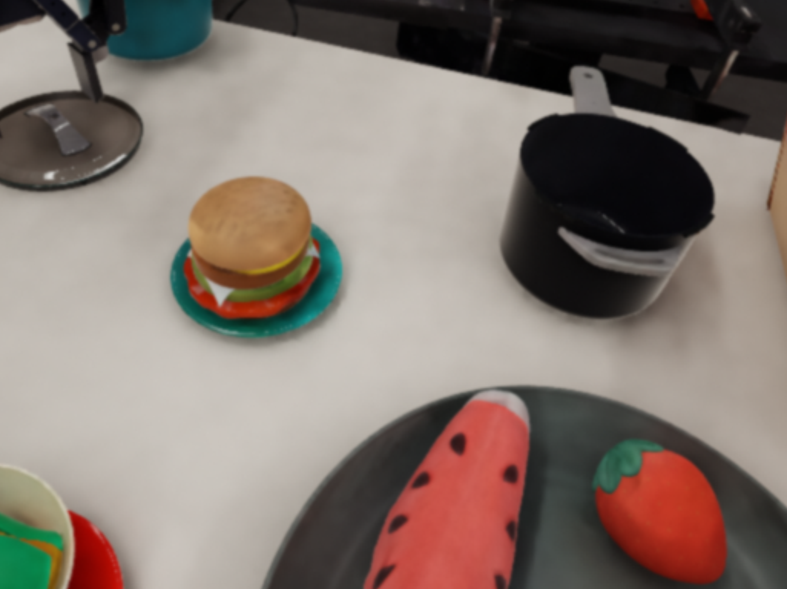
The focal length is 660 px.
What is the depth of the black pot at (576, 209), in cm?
43.0
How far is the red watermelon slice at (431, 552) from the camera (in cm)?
25.7
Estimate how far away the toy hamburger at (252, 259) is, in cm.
36.5
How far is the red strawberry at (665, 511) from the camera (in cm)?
28.4
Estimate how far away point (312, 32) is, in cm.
218.8
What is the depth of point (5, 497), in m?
0.271
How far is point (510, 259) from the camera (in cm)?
41.2
